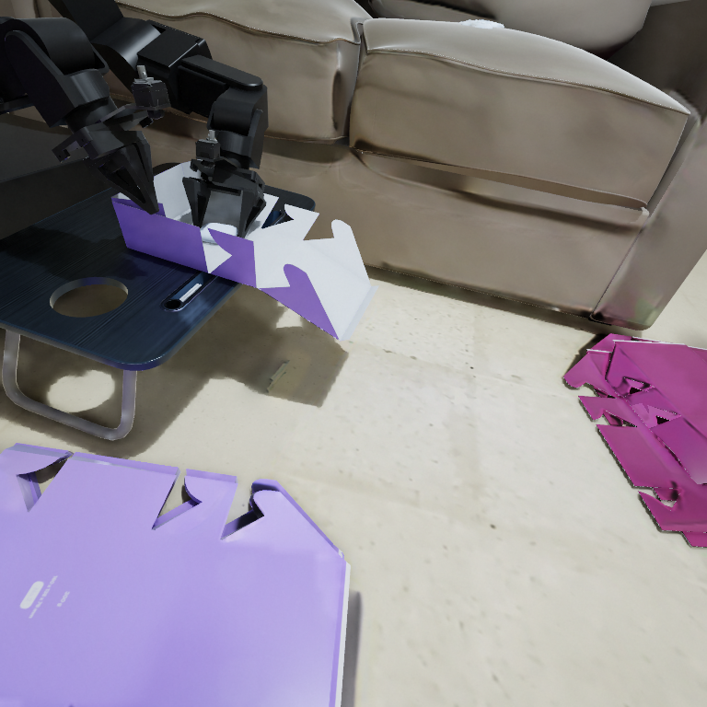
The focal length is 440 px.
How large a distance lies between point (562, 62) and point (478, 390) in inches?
24.90

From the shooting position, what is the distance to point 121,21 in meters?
0.783

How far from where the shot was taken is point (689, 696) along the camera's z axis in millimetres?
473

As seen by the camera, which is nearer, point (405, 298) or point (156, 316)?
point (156, 316)

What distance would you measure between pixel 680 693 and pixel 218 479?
57.5cm

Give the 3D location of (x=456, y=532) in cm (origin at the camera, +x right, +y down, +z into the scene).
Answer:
(13.6, 23.8, 58.7)

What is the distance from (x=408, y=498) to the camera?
0.617 meters

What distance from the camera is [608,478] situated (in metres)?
0.706

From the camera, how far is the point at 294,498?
23.21 inches

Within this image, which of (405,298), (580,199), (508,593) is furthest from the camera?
(405,298)

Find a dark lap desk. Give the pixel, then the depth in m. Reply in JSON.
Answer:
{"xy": [46, 269], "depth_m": 0.593}

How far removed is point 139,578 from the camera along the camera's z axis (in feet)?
1.488

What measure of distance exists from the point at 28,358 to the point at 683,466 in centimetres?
109.2

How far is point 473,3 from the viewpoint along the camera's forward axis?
106.8 cm

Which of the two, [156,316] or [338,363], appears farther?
[338,363]

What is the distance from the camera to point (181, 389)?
715mm

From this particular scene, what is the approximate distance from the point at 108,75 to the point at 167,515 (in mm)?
928

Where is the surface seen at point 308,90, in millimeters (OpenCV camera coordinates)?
(-87, -513, 863)
